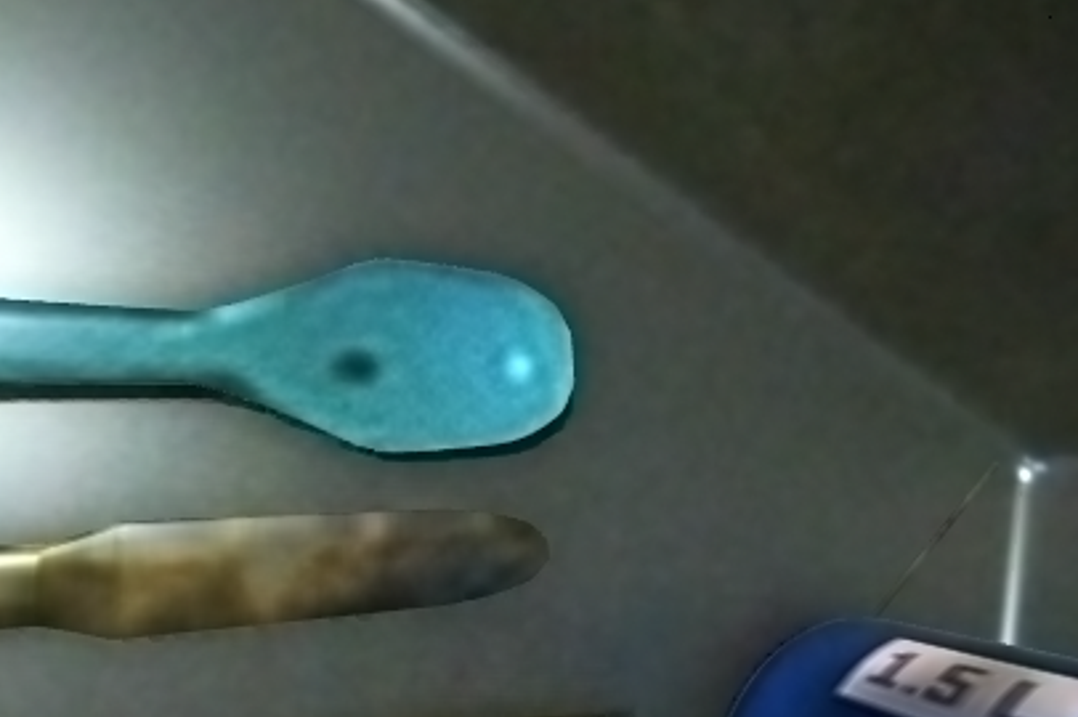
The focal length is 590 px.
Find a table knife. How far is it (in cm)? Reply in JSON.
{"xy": [314, 582], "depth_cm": 10.4}
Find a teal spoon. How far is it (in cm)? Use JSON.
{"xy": [434, 375], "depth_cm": 11.9}
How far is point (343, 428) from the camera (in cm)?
10.8
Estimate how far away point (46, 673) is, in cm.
9.0
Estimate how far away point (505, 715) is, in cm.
11.5
